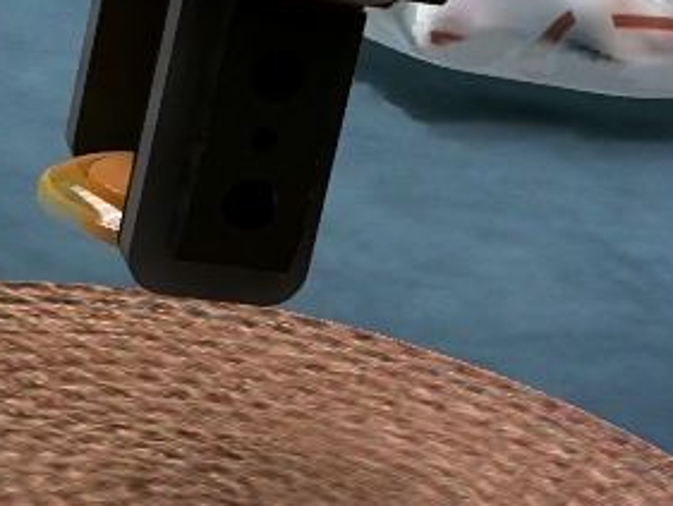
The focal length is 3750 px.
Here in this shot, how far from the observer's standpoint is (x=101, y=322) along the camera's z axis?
1.746 ft

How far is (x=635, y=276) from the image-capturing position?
62.9 cm

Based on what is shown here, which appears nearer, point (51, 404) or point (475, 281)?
point (51, 404)

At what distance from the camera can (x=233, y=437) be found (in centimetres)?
50.3

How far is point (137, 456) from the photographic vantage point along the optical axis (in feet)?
1.605

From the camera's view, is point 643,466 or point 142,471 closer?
point 142,471

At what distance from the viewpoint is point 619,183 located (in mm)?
677

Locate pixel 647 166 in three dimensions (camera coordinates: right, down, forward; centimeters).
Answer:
(5.7, -1.6, 69.0)

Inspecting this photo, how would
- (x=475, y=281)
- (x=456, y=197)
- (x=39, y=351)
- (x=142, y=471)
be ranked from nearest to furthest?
(x=142, y=471) < (x=39, y=351) < (x=475, y=281) < (x=456, y=197)

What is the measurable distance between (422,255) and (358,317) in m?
0.038

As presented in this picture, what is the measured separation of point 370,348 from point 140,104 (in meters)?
0.089

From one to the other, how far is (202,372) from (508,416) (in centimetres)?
4.5

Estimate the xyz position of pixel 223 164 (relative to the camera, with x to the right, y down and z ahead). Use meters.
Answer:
(-0.013, -0.010, 0.428)

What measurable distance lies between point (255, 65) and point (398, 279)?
17.8 centimetres

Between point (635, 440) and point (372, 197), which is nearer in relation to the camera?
point (635, 440)

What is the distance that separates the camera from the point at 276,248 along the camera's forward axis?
1.424 feet

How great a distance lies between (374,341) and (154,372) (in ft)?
0.144

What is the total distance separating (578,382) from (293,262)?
140 mm

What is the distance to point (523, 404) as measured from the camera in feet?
1.765

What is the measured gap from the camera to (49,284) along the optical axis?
542mm

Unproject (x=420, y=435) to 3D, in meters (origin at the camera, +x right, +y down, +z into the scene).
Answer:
(0.012, 0.025, 0.518)

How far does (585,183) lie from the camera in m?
0.672

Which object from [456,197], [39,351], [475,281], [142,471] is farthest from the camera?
[456,197]
